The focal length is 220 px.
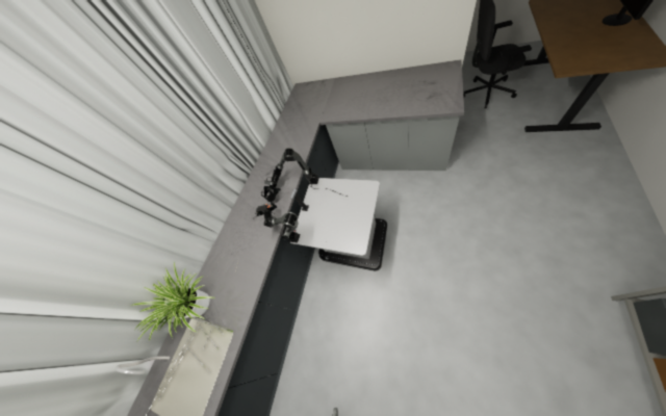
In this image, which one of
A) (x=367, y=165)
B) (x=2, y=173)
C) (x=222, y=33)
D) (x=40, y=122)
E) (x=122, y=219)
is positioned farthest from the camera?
(x=367, y=165)

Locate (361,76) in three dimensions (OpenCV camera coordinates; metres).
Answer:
(0.339, -1.559, 2.591)

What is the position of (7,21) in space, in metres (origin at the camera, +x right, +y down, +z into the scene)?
(-1.381, -0.793, 0.929)

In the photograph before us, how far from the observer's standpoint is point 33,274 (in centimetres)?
105.1

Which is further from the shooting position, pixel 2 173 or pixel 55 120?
pixel 55 120

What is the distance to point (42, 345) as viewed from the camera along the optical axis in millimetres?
1094

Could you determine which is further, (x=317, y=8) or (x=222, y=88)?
(x=317, y=8)

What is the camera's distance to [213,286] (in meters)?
1.735

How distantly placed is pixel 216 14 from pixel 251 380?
293.0cm

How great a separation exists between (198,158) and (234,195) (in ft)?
1.586

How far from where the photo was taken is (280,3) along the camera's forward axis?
218.7 cm

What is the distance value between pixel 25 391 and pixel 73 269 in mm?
576

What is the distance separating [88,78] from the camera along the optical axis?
115.8 cm

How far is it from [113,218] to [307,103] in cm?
211.1

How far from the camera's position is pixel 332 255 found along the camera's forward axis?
236.1cm

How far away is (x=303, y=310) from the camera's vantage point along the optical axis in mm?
2292

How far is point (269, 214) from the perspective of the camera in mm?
1706
